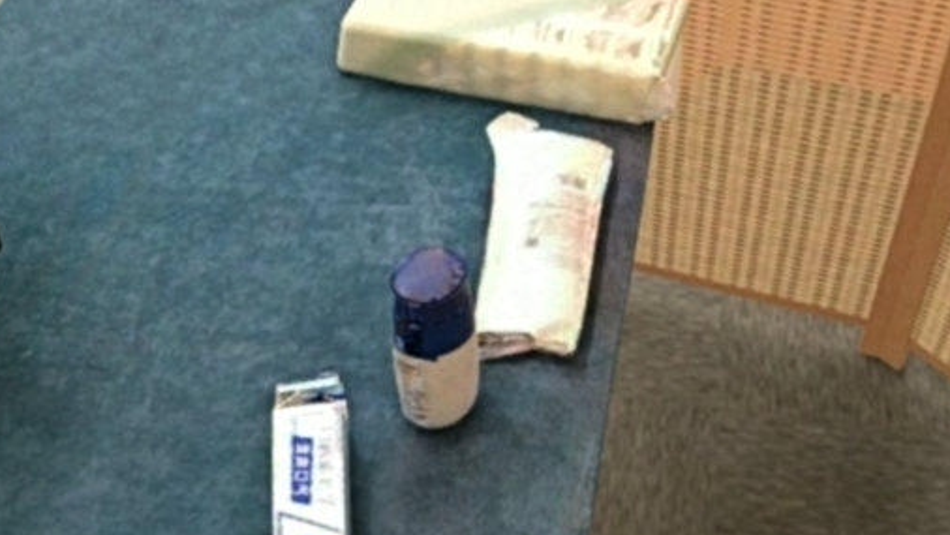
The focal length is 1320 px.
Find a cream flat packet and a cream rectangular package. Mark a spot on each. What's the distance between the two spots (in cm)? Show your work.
Cream flat packet: at (560, 186), depth ≈ 119.3 cm
Cream rectangular package: at (528, 12), depth ≈ 127.6 cm
Gap across the image ≈ 16.9 cm
Depth gap = 127.6 - 119.3 = 8.3 cm
Straight-line distance = sqrt(gap across the image^2 + depth gap^2) = sqrt(16.9^2 + 8.3^2) = 18.8 cm
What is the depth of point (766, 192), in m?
1.827
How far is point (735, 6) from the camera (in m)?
1.598
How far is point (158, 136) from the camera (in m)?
1.276
